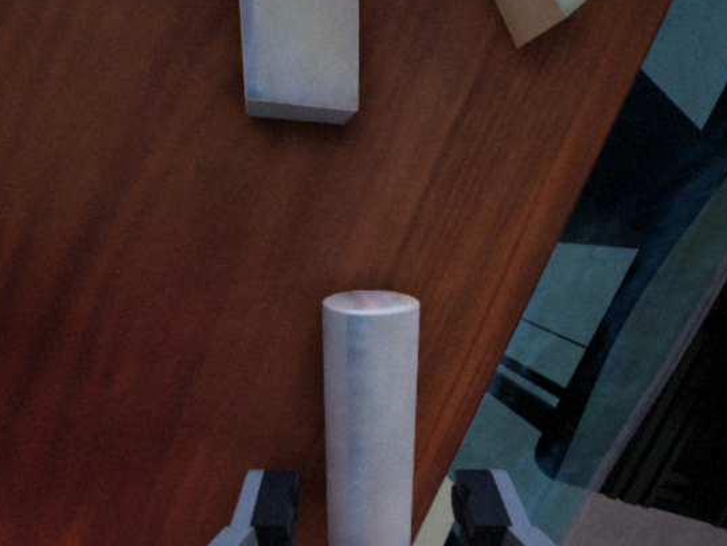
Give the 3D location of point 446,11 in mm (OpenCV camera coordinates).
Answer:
(26, -83, 110)

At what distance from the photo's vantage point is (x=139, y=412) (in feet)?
0.324

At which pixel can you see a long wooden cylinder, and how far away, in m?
(374, 392), 0.090 m

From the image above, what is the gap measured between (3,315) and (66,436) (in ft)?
0.128

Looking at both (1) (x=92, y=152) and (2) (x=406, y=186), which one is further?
(2) (x=406, y=186)

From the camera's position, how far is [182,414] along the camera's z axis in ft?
0.338

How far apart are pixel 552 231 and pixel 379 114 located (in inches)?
3.37

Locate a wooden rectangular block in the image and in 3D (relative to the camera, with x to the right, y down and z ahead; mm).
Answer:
(301, 24), at (-15, -61, 84)

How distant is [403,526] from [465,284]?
8.6 cm

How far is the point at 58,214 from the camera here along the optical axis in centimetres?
8.5

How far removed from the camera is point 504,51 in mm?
118

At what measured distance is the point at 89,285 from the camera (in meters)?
0.090

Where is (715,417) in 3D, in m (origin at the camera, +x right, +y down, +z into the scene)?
(0.285, 0.118, 0.269)

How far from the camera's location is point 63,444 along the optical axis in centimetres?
9.3

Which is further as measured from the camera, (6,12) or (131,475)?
(131,475)

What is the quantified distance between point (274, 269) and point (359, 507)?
78mm

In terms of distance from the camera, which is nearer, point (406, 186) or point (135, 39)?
point (135, 39)

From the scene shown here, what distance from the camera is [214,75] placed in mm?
92

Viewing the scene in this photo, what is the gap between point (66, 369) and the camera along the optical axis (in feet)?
0.298
